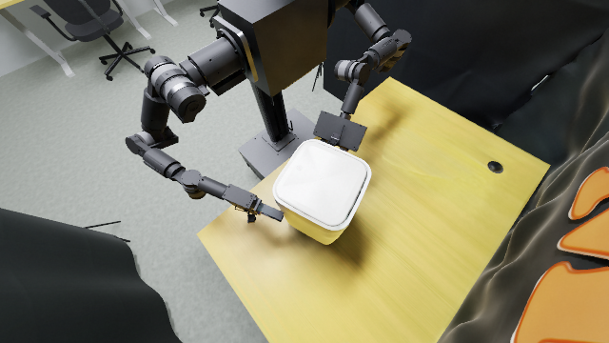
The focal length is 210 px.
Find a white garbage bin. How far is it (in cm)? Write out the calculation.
Position in the image: (317, 190)
Opposite edges: (283, 168), (356, 209)
Size in pixels = √((356 − 283)² + (209 − 168)²) = 84 px
Actual size ≈ 21.6 cm
Depth = focal length × actual size ÷ size in pixels = 210 × 21.6 ÷ 84 = 54.0 cm
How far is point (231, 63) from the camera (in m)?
0.61
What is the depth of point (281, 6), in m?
0.57
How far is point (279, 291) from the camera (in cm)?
70.1
